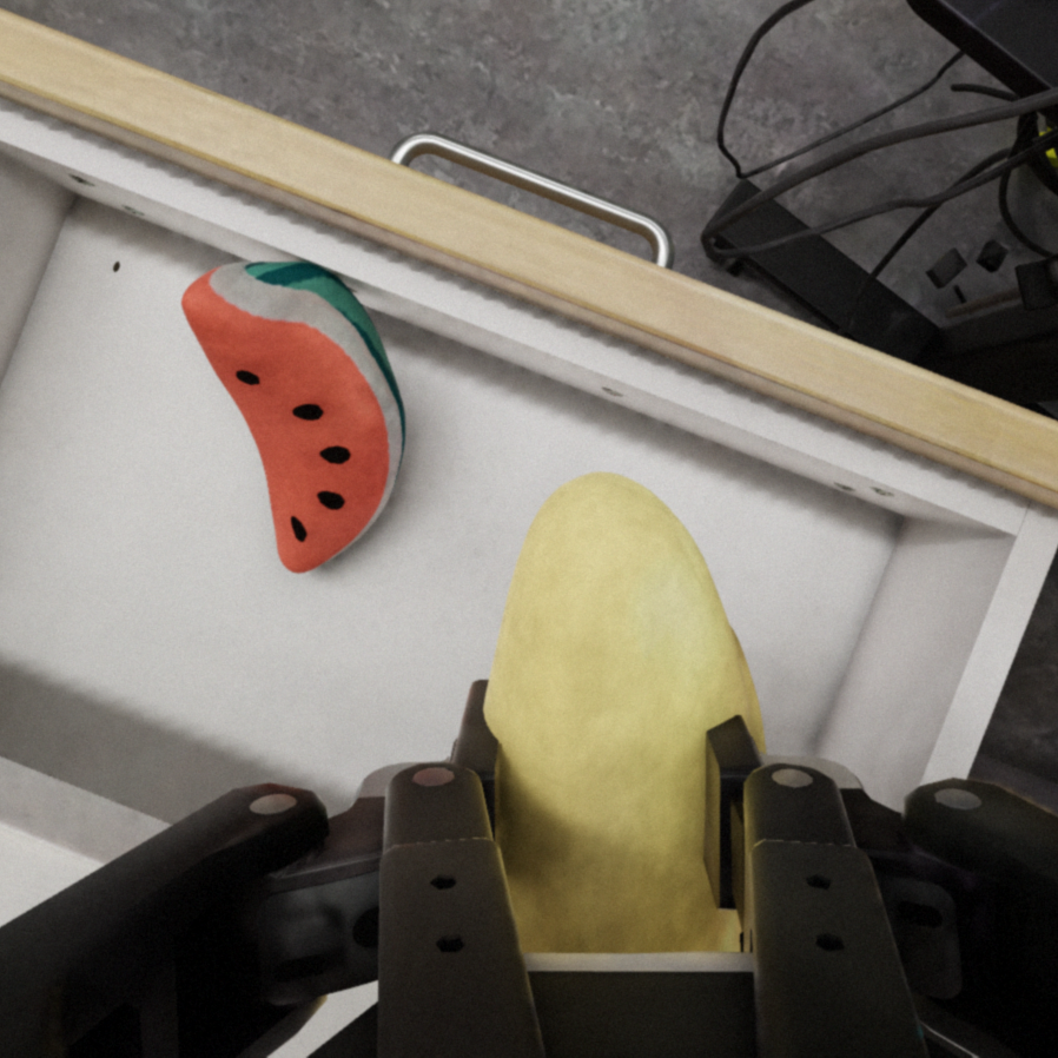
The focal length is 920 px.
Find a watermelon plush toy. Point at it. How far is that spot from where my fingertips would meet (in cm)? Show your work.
Where the fingertips would meet: at (599, 734), depth ≈ 16.2 cm
Watermelon plush toy: at (276, 312), depth ≈ 28.3 cm
Ahead = object depth - fingertip depth = 28.3 - 16.2 = 12.1 cm
Right of the fingertips ≈ -9.4 cm
Down from the fingertips ≈ -9.2 cm
Distance = √(ahead² + right² + down²) = √(12.1² + (-9.4)² + (-9.2)²) = 17.9 cm
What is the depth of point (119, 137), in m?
0.278
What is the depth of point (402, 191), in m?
0.258
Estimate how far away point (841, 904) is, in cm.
8.2
